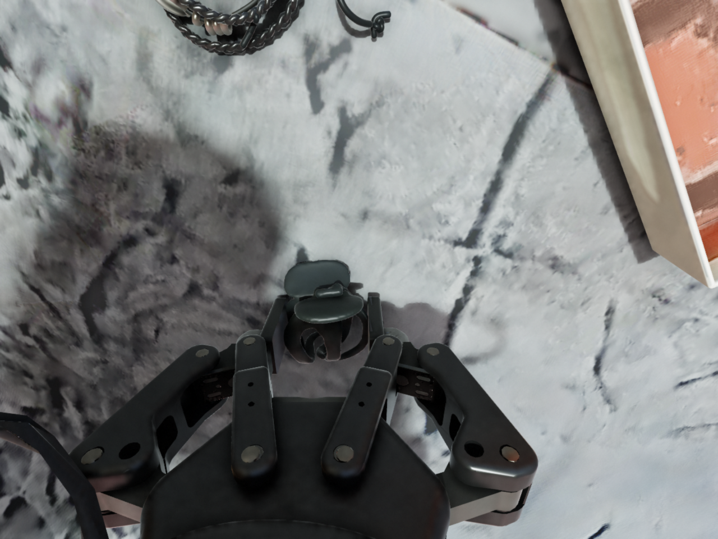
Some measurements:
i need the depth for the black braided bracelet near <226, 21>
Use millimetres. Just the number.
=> 125
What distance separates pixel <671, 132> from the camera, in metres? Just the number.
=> 0.146
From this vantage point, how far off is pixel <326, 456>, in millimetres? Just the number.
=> 96
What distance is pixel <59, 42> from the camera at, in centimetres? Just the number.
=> 14.3
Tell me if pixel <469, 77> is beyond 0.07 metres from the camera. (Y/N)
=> Y
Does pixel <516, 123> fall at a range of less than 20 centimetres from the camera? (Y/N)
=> Y
